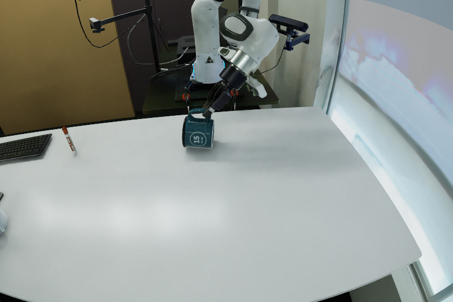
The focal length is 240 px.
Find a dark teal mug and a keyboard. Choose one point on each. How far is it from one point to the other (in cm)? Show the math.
Dark teal mug: pixel (193, 131), depth ≈ 72.6 cm
Keyboard: pixel (20, 151), depth ≈ 82.3 cm
Offset across the image ≈ 75.9 cm
Depth offset = 82.3 - 72.6 = 9.7 cm
Distance = sqrt(offset across the image^2 + depth offset^2) = sqrt(75.9^2 + 9.7^2) = 76.5 cm
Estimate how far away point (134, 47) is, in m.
2.16
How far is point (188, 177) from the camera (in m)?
0.69
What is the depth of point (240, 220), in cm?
55.6
